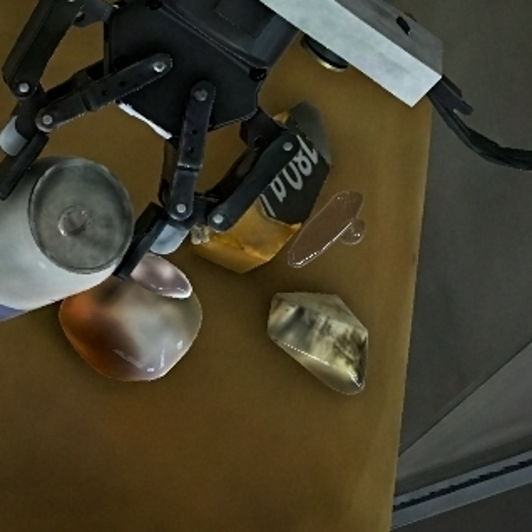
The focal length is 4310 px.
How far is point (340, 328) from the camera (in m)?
2.241
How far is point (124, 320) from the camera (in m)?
2.188
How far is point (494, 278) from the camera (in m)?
3.036
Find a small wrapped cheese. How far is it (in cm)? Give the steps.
Pixel: (305, 338)
Edge pixels: (276, 294), (366, 369)
Size in pixels = sqrt((366 - 276)^2 + (369 - 294)^2) = 117 px
True size ≈ 6.3 cm
Distance = focal length * true size / size in pixels = 4310 * 6.3 / 117 = 232.1 cm
